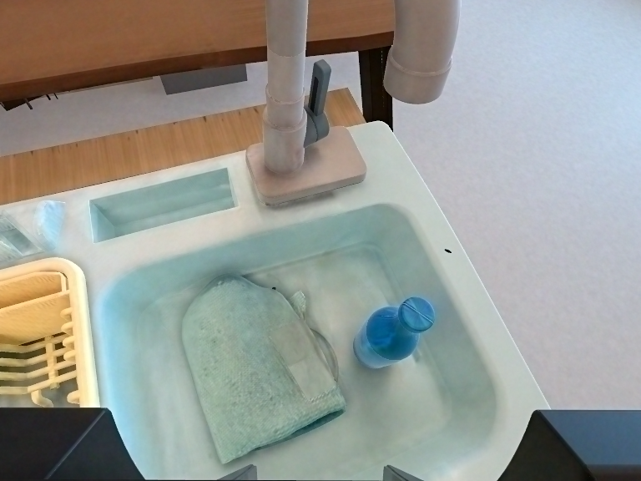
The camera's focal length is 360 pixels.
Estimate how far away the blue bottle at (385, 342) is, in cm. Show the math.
True span ≈ 3.0 cm
Edges: (367, 319), (399, 360)
Apparent span = √((399 − 367)² + (360 − 319)²) = 52 px
Depth = focal length × true span / apparent span = 360 × 3.0 / 52 = 20.8 cm
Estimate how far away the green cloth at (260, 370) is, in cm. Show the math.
True span ≈ 12.0 cm
Edges: (225, 274), (285, 440)
Apparent span = √((285 − 225)² + (440 − 274)²) = 177 px
Depth = focal length × true span / apparent span = 360 × 12.0 / 177 = 24.4 cm
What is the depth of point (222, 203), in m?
0.291
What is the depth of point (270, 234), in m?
0.245
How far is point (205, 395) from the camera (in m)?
0.241
